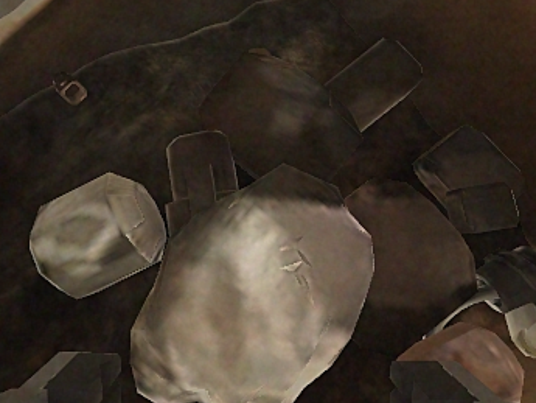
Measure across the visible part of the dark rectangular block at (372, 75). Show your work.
True size: about 3.1 cm
Edges: (358, 57), (395, 104)
Apparent size = sqrt((395 - 358)^2 + (104 - 57)^2) = 60 px
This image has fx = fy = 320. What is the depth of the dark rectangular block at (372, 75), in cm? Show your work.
Depth = focal length * true size / apparent size = 320 * 3.1 / 60 = 16.5 cm
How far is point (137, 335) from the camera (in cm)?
9.4
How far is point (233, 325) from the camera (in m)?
0.086
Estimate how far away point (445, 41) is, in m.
0.151
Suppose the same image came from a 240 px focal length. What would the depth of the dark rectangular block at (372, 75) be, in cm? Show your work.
Depth = focal length * true size / apparent size = 240 * 3.1 / 60 = 12.4 cm
